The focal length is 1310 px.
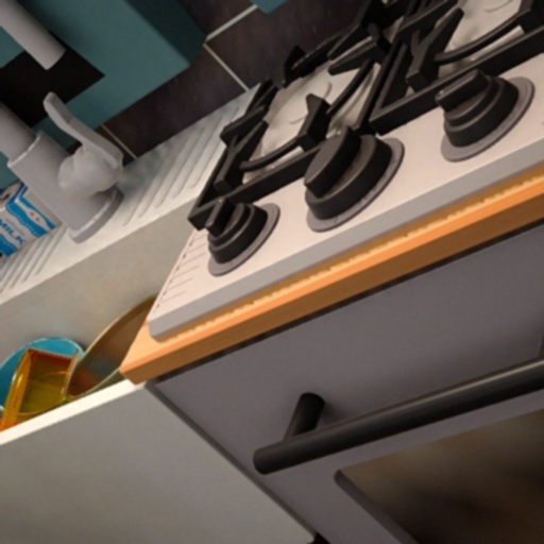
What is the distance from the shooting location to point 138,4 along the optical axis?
835 mm

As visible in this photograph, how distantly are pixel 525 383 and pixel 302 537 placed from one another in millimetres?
253

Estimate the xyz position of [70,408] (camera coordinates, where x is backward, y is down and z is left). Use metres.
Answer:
(-0.752, 0.078, 0.115)

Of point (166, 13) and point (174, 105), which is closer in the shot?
point (166, 13)

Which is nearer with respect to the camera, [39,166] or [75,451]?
[75,451]

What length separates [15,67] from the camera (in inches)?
35.34

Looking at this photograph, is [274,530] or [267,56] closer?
[274,530]

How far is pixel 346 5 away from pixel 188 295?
25.2 cm

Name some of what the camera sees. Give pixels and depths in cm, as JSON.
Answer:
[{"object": "tap lever", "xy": [88, 168], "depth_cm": 89.2}, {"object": "knob", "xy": [476, 109], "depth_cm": 54.8}, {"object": "tap spout", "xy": [44, 41], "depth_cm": 83.5}]

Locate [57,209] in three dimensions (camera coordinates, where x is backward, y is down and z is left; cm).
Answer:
(-92.4, -4.4, 15.1)

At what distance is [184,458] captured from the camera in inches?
28.93

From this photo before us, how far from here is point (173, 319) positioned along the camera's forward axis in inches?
26.60

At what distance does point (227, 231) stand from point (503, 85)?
168 millimetres

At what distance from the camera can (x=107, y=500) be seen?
2.621 ft

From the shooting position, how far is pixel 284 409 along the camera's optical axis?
0.678 meters

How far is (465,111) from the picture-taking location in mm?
550

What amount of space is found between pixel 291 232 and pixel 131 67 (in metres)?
0.284

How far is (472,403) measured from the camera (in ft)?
1.838
